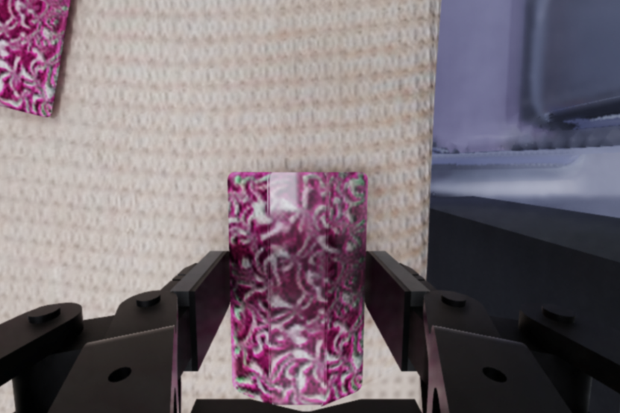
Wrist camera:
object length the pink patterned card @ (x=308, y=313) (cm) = 8.7
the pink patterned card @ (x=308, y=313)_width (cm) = 5.2
